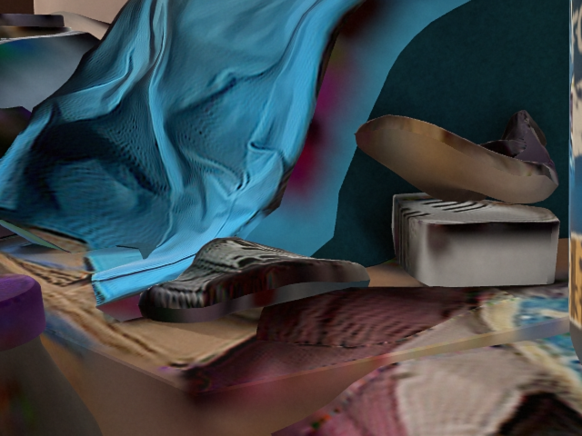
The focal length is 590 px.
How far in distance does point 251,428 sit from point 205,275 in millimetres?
82

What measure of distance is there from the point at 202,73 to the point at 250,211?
4.78 inches

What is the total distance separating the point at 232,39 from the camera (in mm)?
407

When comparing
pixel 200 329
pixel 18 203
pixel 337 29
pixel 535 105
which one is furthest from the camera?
pixel 18 203

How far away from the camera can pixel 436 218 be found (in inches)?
13.26

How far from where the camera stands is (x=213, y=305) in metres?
0.28

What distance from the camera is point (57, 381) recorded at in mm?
223

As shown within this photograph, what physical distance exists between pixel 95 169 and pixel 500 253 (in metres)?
0.29

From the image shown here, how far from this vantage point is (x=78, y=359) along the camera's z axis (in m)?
0.28

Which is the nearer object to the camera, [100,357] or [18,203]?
[100,357]

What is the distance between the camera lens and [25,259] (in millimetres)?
395

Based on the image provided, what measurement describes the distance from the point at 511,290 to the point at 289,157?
148 millimetres

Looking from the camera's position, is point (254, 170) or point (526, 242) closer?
point (526, 242)

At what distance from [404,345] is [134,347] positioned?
0.12 m

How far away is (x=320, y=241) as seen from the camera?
35.0 cm

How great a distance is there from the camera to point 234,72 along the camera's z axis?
403 mm

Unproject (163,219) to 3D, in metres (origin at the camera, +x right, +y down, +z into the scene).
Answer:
(-0.093, 0.001, 0.432)

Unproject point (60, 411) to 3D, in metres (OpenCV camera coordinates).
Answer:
(-0.084, 0.071, 0.217)

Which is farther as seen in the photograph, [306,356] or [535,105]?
[535,105]

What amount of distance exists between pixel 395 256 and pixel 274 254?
0.10m

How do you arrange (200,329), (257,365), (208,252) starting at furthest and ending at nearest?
(208,252) > (200,329) > (257,365)

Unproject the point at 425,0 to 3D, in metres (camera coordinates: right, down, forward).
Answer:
(0.077, -0.126, 0.342)

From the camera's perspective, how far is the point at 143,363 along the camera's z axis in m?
0.26
